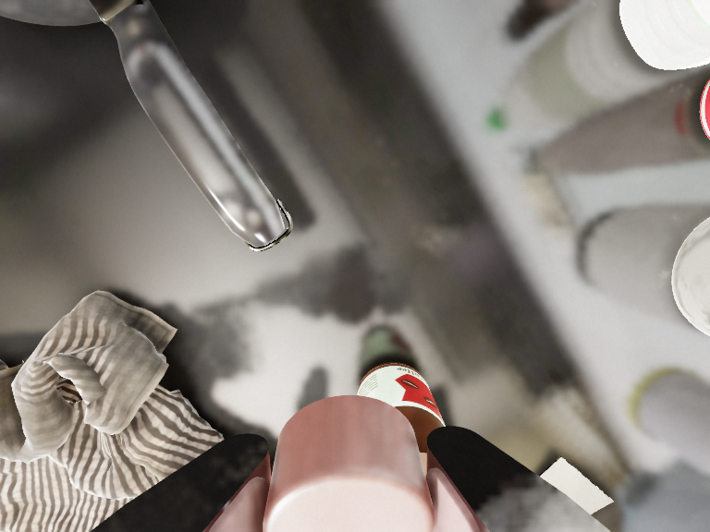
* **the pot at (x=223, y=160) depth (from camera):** 0.144m
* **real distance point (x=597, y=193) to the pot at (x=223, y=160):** 0.233m
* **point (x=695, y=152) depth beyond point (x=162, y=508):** 0.129m
